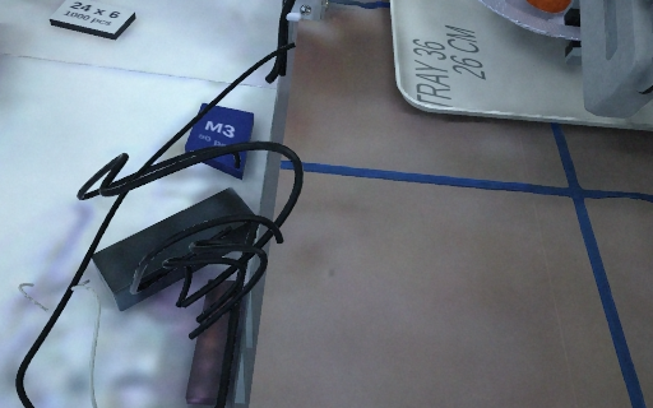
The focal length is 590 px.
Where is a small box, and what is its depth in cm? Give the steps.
Position in the image: (100, 21)
Opposite edges: (57, 9), (128, 26)
Span in the image = sqrt((128 - 57)^2 + (26 - 9)^2) = 73 px
True span: about 8.5 cm
Distance from the camera = focal length * true span / span in the image = 590 * 8.5 / 73 = 68.7 cm
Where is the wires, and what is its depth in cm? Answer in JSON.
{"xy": [116, 190], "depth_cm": 39.7}
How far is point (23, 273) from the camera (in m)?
0.48
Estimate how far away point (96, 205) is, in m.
0.53
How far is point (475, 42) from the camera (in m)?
0.59
